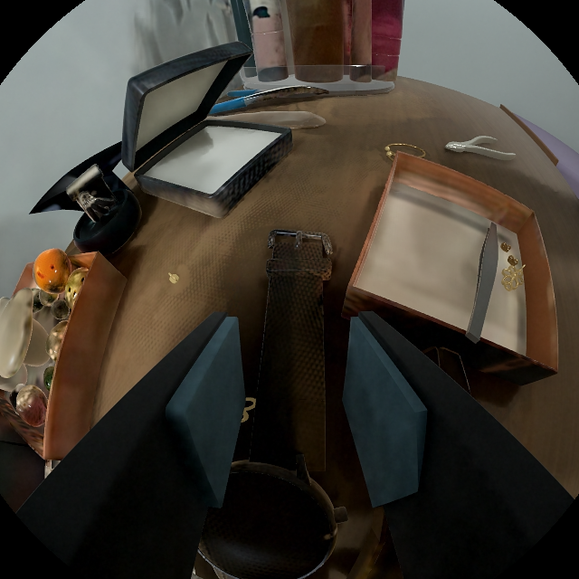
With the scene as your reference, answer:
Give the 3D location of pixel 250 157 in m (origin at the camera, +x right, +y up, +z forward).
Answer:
(-0.023, 0.076, 0.126)

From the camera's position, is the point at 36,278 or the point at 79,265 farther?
the point at 79,265

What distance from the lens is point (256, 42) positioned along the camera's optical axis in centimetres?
17.0

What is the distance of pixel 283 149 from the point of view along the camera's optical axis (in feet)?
0.45

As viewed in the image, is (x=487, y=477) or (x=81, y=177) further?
(x=81, y=177)

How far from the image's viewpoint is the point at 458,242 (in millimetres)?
95

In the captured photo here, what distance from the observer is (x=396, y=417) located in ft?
0.10

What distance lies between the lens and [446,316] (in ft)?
0.26

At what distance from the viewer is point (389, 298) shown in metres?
0.09

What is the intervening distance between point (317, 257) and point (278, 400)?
0.178ft

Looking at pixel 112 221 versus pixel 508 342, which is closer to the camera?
pixel 508 342

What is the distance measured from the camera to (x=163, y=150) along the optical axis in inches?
5.51

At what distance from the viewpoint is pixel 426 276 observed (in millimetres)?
88

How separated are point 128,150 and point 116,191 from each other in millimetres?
30

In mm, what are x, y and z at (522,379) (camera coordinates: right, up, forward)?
(87, -34, 57)

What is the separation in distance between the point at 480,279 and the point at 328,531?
9.0cm

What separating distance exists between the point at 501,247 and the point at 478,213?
0.080 ft
